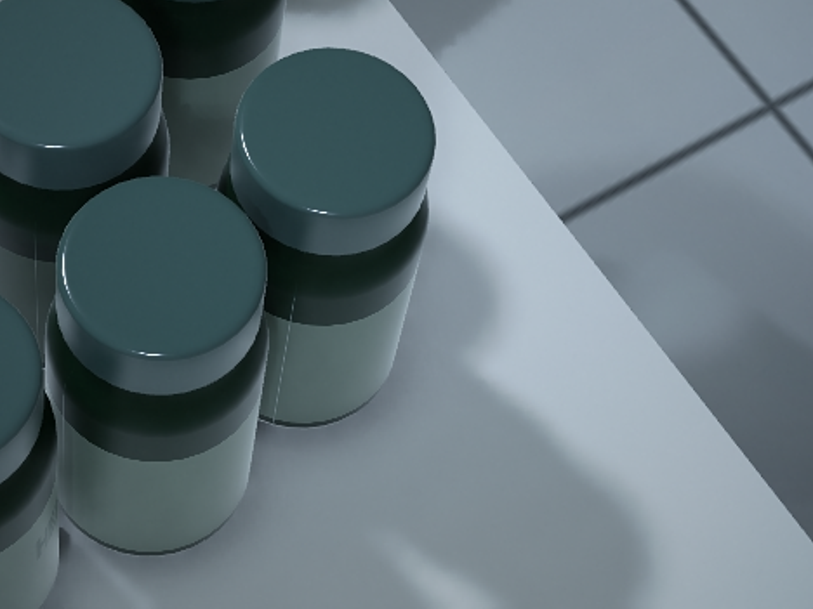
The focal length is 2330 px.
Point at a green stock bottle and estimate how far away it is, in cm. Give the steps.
Location: (143, 410)
Edge pixels: (45, 366), (265, 366)
Size in the image = 265 - 45 = 220 px
Actual size ≈ 4.8 cm
Distance from the camera = focal length * actual size / size in the image = 2330 * 4.8 / 220 = 50.8 cm
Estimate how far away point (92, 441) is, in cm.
50.9
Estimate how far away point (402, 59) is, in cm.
64.0
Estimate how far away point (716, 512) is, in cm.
57.8
